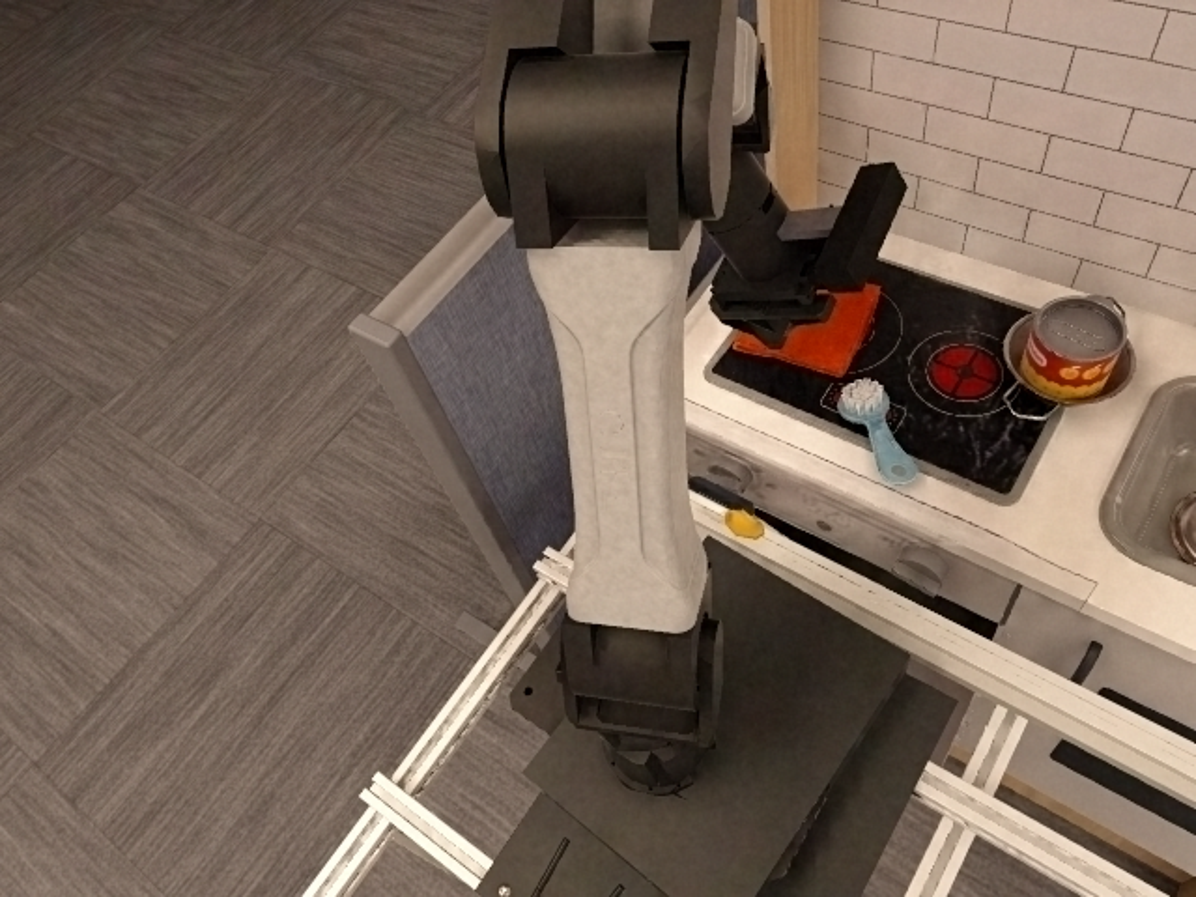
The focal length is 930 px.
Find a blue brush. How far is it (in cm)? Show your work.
Location: (866, 397)
Opposite edges: (849, 383), (913, 478)
Span in pixels = sqrt((913 - 849)**2 + (478 - 383)**2) = 115 px
Real span ~ 9.4 cm
Distance = focal length * real span / span in pixels = 930 * 9.4 / 115 = 76.0 cm
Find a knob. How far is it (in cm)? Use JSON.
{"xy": [920, 569], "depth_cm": 74.9}
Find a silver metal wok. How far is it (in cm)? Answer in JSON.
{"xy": [1013, 339], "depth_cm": 75.7}
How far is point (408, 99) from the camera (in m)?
2.268
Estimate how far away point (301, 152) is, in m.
2.225
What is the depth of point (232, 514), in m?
1.652
